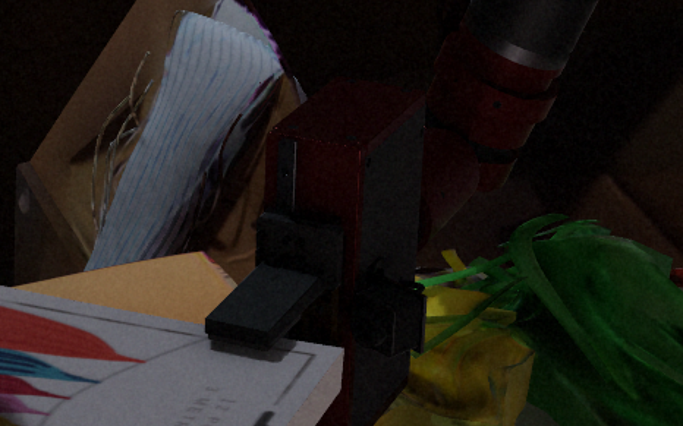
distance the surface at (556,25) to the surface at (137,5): 0.84m
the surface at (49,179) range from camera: 1.88m
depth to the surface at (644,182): 1.96m
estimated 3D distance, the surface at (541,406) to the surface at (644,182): 0.75m
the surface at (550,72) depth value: 1.09m
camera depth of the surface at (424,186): 1.04m
